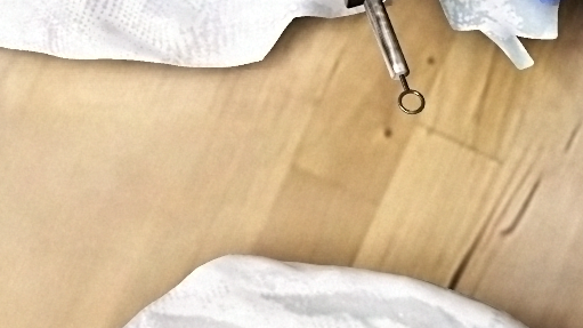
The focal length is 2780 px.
Question: At what distance from the camera does the small metal whisk at <387, 45> appear in centimetres? Answer in a sentence.
Answer: The depth is 88.3 cm.

Question: What is the distance between the camera and the spot at <325, 36> in centimetres? Answer in a sentence.
Answer: That's 95.3 cm.

Question: the spot at <434, 97> further than 70 cm from cam
Write 1 for yes and 0 for no.
Answer: 1

Question: What's the length of the vector from the spot at <434, 97> to the small metal whisk at <387, 45> in centimetres? Tell me briefly.
Answer: About 7.6 cm apart.

Question: Please report the distance between the lens and the spot at <112, 13>. Give it in centimetres. Answer in a sentence.
Answer: I'd say 93.2 cm.

